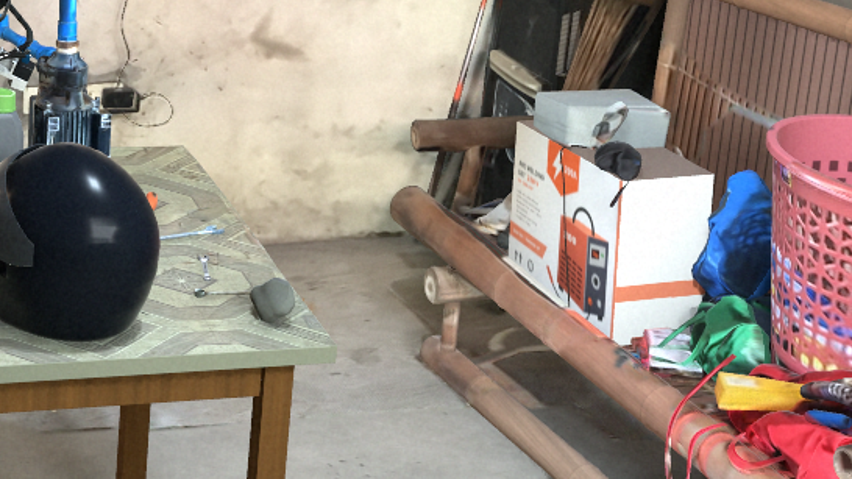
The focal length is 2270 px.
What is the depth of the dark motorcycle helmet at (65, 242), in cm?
335.4
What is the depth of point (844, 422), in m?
3.98
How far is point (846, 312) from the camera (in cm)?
416.2
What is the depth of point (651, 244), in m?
4.57
